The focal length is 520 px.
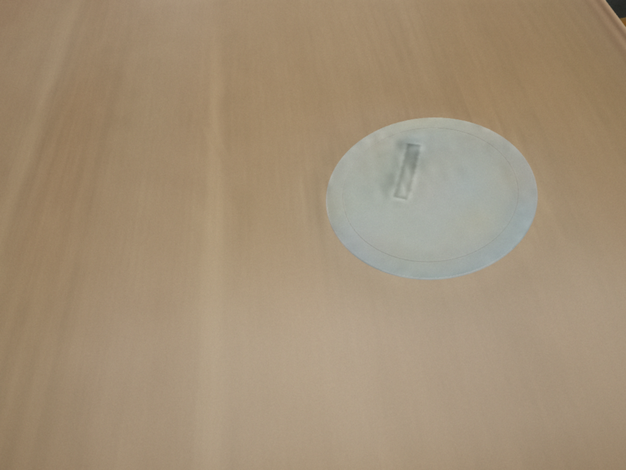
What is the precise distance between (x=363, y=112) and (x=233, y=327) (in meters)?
0.104

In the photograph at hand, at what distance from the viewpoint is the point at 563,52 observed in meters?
0.214

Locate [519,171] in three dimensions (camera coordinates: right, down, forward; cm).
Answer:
(7.2, -2.2, 18.3)

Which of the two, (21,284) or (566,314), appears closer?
(566,314)

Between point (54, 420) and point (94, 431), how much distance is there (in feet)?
0.049

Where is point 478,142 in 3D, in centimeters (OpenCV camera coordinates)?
(6.1, -3.4, 19.4)

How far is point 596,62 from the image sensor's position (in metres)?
0.207

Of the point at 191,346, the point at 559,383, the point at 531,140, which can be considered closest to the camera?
the point at 559,383

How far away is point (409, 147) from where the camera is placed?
19.9 cm

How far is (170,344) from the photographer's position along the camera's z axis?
171 millimetres

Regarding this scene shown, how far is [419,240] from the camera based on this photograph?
175 mm

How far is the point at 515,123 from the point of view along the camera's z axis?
0.647 ft

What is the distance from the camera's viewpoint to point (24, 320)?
0.188 meters

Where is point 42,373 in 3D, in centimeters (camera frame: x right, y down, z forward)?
(-9.0, 4.6, 17.4)

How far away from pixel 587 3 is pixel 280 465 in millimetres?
225

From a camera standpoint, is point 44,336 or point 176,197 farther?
point 176,197

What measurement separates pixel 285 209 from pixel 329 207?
1.7cm

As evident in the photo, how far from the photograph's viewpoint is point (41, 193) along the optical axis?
0.225m

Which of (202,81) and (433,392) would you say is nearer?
(433,392)

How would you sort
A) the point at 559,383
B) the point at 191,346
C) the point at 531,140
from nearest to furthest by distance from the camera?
the point at 559,383
the point at 191,346
the point at 531,140

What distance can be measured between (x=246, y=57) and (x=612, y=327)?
0.192 m

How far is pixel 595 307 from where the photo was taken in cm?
15.2

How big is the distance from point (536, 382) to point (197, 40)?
0.731 ft
